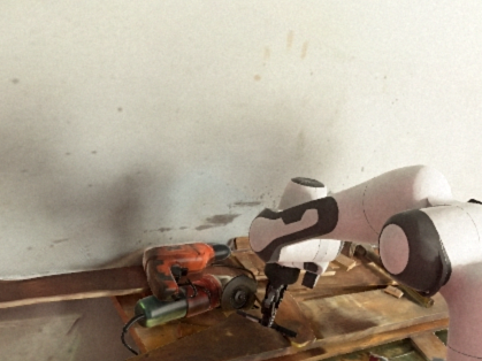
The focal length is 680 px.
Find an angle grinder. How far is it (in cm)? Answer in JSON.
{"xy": [237, 296], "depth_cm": 157.3}
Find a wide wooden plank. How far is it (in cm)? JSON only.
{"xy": [200, 346], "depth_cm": 140.8}
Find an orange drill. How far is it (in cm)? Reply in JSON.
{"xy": [163, 262], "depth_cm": 155.4}
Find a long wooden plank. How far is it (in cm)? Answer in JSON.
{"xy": [74, 286], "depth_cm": 144.6}
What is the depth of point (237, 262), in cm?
173.5
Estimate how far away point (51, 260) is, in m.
1.479
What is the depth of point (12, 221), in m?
1.385
